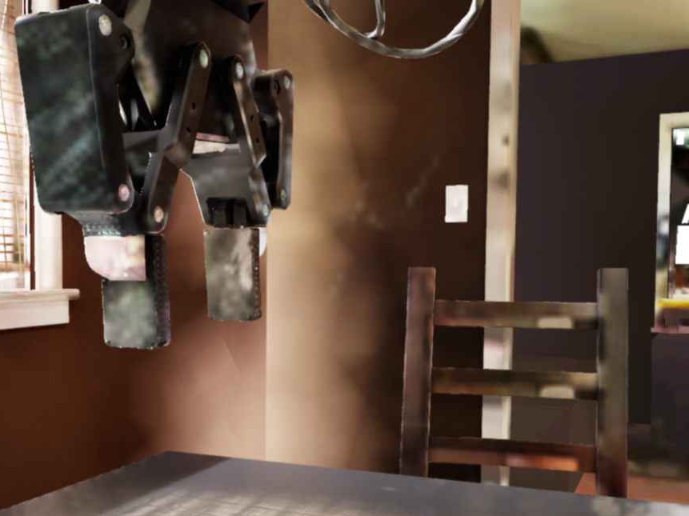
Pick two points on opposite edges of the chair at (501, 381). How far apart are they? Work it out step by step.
Real size ≈ 39.8 cm
Endpoints: (403, 381), (627, 383)
Size in pixels = √((627 − 403)² + (383 − 381)²) = 224 px
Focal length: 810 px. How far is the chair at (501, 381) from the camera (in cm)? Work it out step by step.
Distance from the camera = focal length × real size / size in pixels = 810 × 39.8 / 224 = 143.9 cm
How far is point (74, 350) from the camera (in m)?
1.92
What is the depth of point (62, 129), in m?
0.24
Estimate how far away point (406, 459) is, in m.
1.53
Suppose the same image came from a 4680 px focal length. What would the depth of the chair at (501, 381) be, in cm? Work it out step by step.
Distance from the camera = focal length × real size / size in pixels = 4680 × 39.8 / 224 = 831.5 cm
